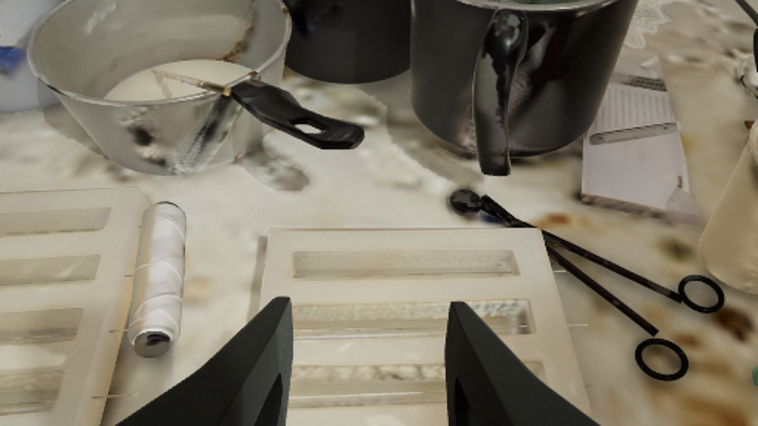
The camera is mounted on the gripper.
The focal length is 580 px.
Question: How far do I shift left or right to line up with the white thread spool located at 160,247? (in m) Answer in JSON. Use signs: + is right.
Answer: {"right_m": -0.133}

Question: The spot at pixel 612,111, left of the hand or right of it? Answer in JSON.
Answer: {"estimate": "right"}

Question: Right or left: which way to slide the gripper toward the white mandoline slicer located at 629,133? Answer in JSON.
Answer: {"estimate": "right"}

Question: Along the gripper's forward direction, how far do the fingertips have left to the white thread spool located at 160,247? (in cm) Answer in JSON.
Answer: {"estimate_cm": 20.3}

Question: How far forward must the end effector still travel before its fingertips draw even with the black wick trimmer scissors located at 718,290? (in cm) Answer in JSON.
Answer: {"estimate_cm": 20.1}

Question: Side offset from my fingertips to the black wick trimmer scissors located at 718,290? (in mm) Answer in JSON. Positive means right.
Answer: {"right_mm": 216}

